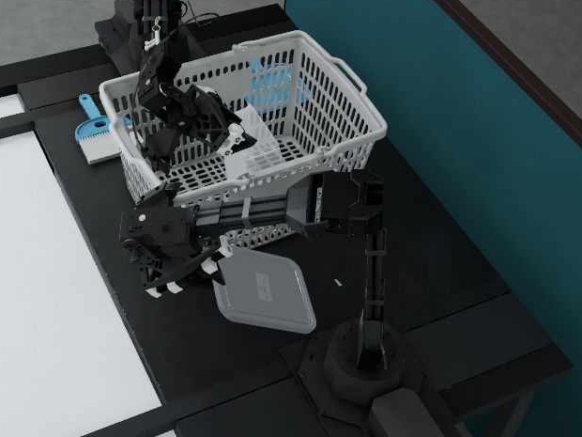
[request] Is the grey basket at (236, 80) out past 2.4 meters from the camera?
[reply] No
[request] Which is nearer to us in this shot, point (149, 62) or point (516, 174)? Use a full sentence.
[reply] Measured from the camera, the closer of point (149, 62) and point (516, 174) is point (149, 62).
[request] point (514, 316) vs point (423, 110), which is further away
Use a full sentence.
[reply] As for point (514, 316) and point (423, 110), the farther away is point (423, 110).
[request] Which object lies further away from the lens, the blue hand brush at (91, 140) or point (313, 185)? Use a full sentence.
[reply] Comparing point (313, 185) and the blue hand brush at (91, 140), the more distant object is the blue hand brush at (91, 140).
